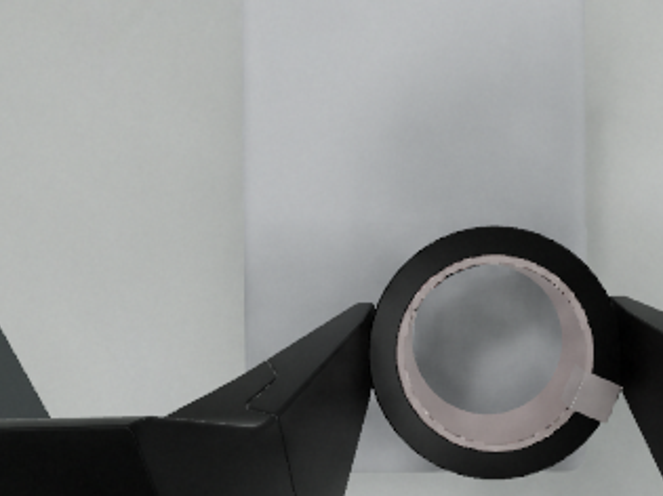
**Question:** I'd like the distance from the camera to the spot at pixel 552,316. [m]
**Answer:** 0.126

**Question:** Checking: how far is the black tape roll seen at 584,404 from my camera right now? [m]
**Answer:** 0.086

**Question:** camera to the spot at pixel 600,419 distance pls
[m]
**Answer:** 0.085

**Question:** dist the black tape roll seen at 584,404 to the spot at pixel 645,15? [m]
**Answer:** 0.172

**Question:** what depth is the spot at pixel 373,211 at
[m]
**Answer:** 0.142

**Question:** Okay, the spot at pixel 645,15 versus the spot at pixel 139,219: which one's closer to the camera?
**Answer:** spot at pixel 645,15

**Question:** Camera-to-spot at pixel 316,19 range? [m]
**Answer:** 0.148

